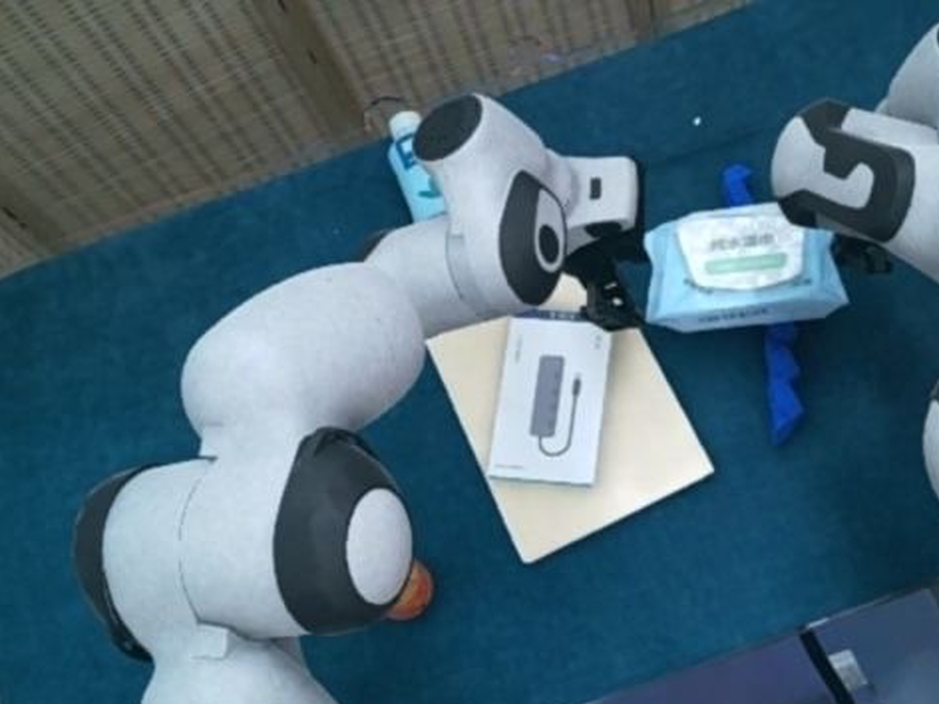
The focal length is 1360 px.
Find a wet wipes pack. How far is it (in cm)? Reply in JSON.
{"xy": [719, 289], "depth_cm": 133.0}
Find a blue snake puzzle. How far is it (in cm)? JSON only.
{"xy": [776, 356], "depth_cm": 139.1}
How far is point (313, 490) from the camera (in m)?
0.766
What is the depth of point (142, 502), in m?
0.807
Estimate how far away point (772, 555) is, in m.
1.364
